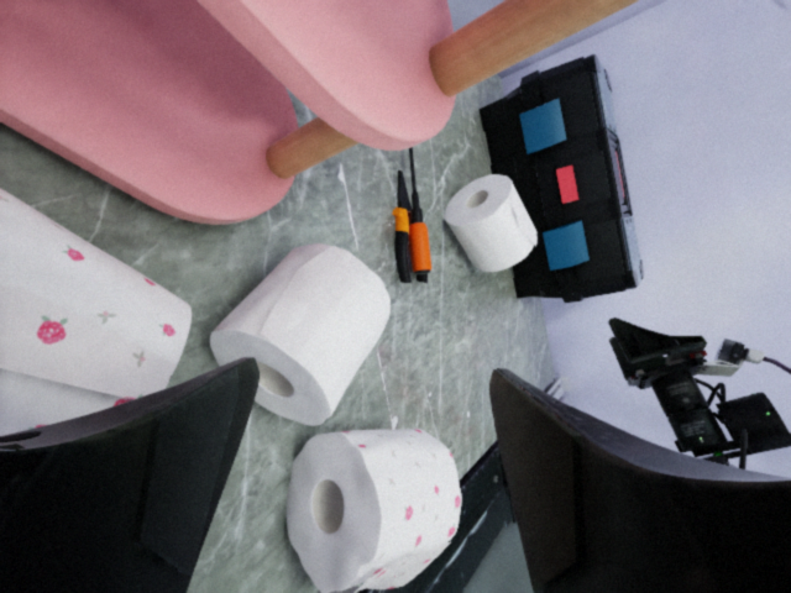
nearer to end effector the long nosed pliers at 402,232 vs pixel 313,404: pixel 313,404
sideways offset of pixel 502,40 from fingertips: right: 2.3 inches
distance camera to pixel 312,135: 11.6 inches
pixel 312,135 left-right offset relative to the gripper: left: 2.3 inches
